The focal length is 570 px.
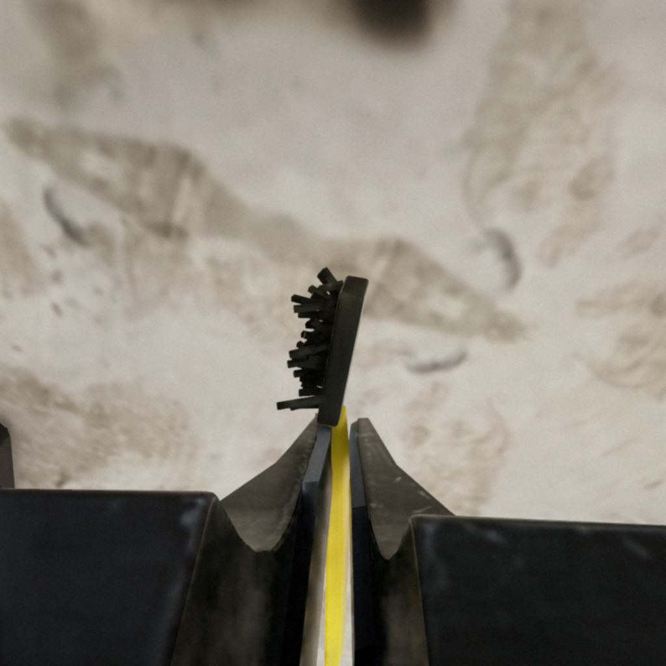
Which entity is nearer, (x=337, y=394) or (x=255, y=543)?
(x=255, y=543)

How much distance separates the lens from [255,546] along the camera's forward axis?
0.209ft

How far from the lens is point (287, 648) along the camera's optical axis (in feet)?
0.25

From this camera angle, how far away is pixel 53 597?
30mm

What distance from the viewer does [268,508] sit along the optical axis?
0.09 metres

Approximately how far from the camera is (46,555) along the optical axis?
3.1cm

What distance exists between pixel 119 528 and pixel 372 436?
0.10 meters

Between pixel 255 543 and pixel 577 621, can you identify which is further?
pixel 255 543

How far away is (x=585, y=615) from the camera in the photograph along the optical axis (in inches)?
1.16

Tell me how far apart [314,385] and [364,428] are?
0.02m

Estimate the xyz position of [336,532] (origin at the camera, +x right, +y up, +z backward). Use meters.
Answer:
(0.001, -0.058, -0.164)

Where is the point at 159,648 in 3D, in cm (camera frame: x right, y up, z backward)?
(-0.9, -1.6, -2.8)

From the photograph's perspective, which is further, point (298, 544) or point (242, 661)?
point (298, 544)

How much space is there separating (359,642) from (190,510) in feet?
0.18

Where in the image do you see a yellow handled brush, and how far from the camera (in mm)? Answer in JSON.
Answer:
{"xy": [337, 311], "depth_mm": 115}

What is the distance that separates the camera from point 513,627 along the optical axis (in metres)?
0.03

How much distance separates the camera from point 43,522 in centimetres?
3.3
